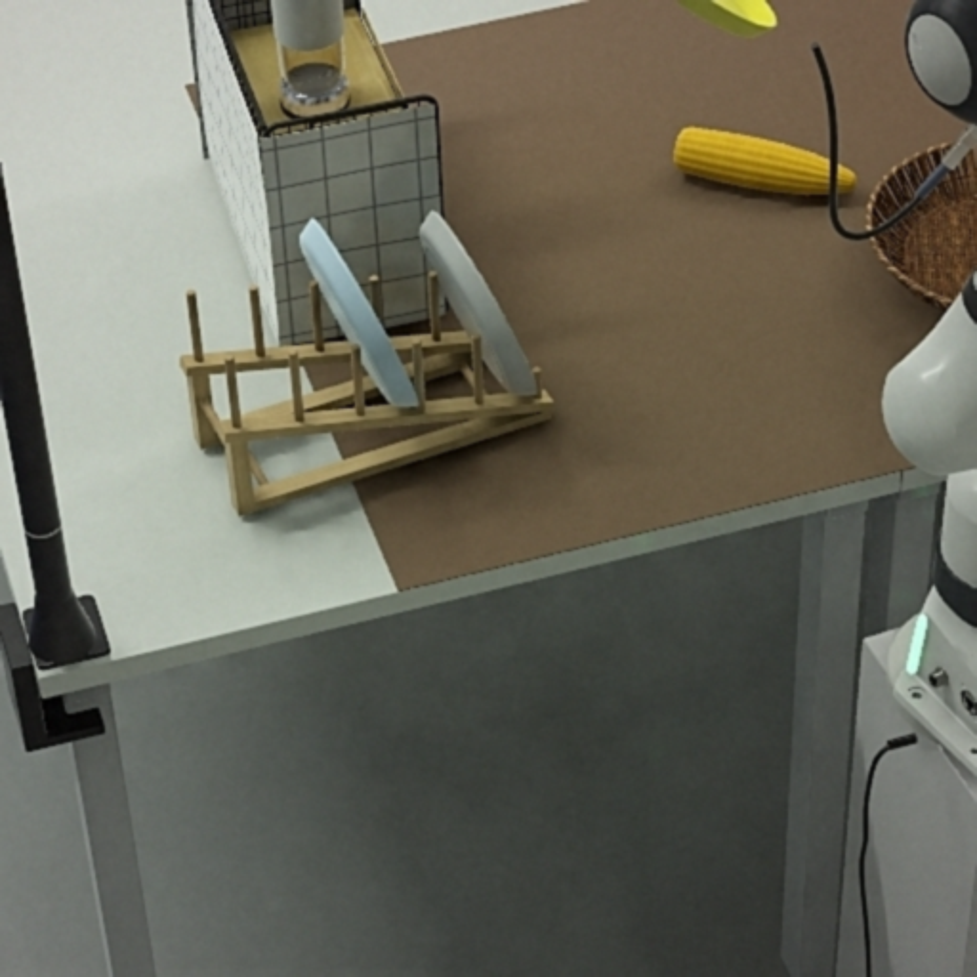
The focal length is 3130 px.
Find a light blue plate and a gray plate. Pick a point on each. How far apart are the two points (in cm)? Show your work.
Light blue plate: pixel (392, 388), depth ≈ 268.6 cm
Gray plate: pixel (453, 262), depth ≈ 270.7 cm
Difference across the image ≈ 12.1 cm
Depth difference = 270.7 - 268.6 = 2.1 cm
Straight-line distance = sqrt(difference across the image^2 + depth difference^2) = sqrt(12.1^2 + 2.1^2) = 12.3 cm
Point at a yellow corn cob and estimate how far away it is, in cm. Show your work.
Location: (790, 170)
Opposite edges: (748, 188), (758, 137)
Apparent size = sqrt((758 - 748)^2 + (188 - 137)^2) = 52 px
Actual size ≈ 5.0 cm
Depth = focal length * actual size / apparent size = 3130 * 5.0 / 52 = 301.0 cm
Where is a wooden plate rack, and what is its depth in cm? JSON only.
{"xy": [327, 420], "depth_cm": 272.1}
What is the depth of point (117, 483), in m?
2.784
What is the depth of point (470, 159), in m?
3.123
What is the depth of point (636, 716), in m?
3.582
